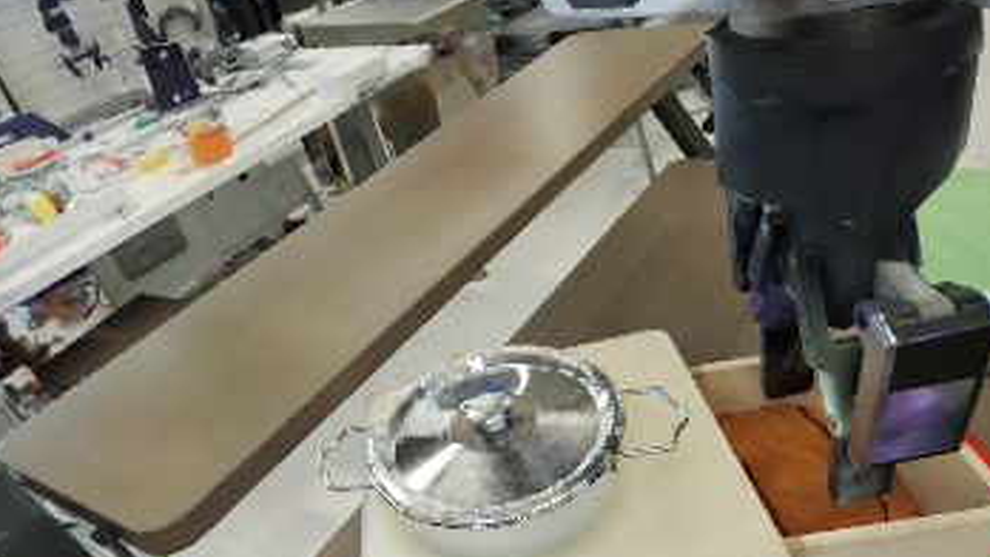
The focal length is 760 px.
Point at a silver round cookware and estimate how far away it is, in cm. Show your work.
Location: (439, 427)
Endpoints: (372, 434), (620, 434)
Size in pixels = 620 - 372 = 248 px
Real size ≈ 9.6 cm
Distance from the camera = focal length × real size / size in pixels = 760 × 9.6 / 248 = 29.4 cm
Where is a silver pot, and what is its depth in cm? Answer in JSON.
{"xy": [564, 530], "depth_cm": 26.8}
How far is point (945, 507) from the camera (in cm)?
31.4
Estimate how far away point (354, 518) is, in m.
0.466
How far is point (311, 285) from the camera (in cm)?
44.2
